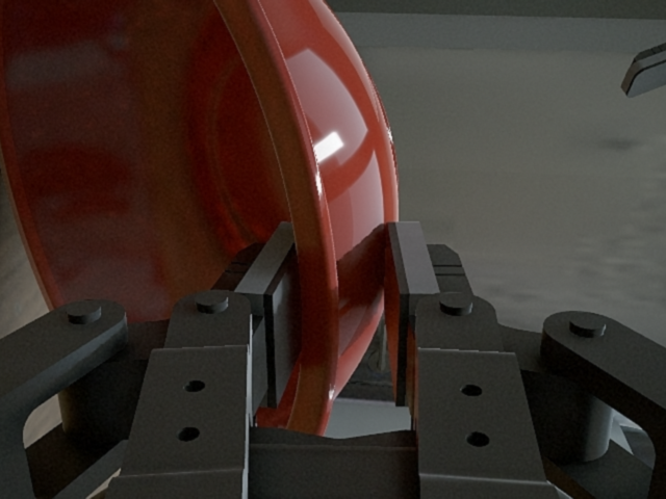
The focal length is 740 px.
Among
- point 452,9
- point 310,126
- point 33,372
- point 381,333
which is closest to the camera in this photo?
point 33,372

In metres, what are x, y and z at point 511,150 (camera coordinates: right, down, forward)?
(0.451, -0.252, 1.885)

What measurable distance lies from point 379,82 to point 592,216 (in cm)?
65.2

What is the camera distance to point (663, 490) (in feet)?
0.304

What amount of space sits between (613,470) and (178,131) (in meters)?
0.182

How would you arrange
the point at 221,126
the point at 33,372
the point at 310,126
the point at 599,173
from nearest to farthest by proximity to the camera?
the point at 33,372 → the point at 310,126 → the point at 221,126 → the point at 599,173

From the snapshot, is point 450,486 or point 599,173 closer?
point 450,486

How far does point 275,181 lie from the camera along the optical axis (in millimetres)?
217

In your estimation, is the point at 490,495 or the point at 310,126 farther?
the point at 310,126

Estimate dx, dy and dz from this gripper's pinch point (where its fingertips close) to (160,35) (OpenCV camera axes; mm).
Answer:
(-56, -72, 76)

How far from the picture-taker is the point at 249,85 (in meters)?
0.213

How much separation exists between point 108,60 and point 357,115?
12.1 centimetres

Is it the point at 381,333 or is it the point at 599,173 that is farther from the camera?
the point at 381,333

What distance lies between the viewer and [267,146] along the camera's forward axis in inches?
8.46

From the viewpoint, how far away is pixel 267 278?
127 millimetres

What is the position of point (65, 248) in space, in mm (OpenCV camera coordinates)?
(-90, 0, 248)

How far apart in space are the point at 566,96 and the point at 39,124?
1745 millimetres

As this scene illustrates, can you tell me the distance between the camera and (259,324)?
0.394ft

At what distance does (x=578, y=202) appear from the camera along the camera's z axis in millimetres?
1920

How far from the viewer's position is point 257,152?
0.721 feet

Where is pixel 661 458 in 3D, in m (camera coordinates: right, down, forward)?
(0.040, 0.026, 0.092)

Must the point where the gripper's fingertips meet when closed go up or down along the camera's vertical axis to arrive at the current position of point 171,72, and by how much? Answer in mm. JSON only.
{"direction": "up", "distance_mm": 63}

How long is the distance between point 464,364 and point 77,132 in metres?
0.192

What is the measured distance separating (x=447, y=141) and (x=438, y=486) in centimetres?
187.4

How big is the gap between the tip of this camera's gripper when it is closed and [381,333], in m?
1.936

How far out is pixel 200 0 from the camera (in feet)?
0.704

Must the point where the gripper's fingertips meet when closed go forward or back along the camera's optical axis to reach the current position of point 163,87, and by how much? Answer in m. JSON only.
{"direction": "forward", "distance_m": 0.088}
